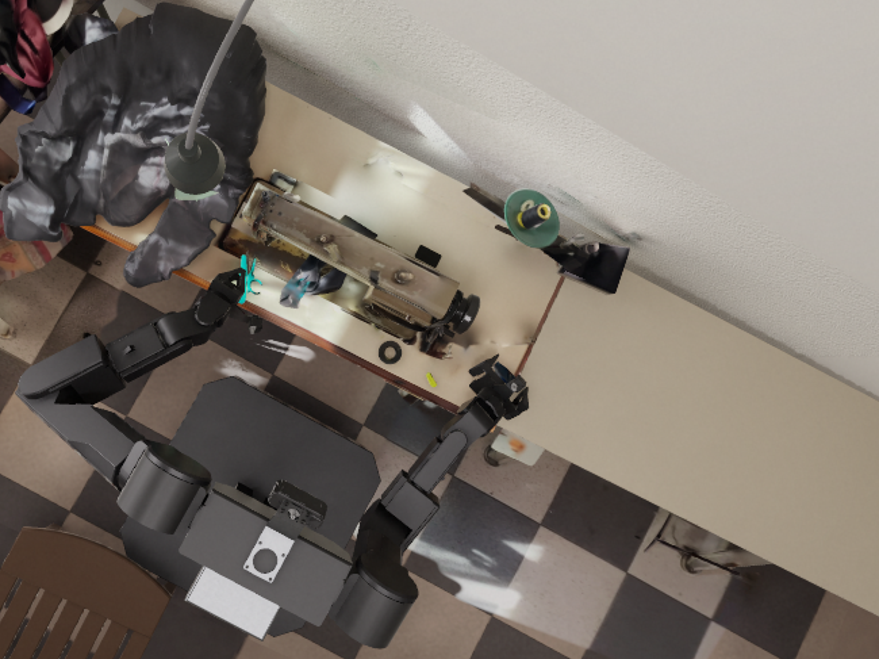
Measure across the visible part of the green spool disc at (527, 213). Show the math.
Physical size ≈ 14.3 cm
Edge pixels: (509, 196), (554, 240)
Size in pixels = √((554 − 509)² + (240 − 196)²) = 63 px
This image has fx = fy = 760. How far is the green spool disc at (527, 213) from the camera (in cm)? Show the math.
Depth = focal length × physical size / size in pixels = 760 × 14.3 / 63 = 172.5 cm
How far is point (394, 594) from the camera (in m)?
1.23
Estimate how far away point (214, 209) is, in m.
1.71
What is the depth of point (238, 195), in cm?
171.8
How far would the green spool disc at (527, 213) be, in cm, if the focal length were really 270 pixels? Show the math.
Depth = focal length × physical size / size in pixels = 270 × 14.3 / 63 = 61.3 cm
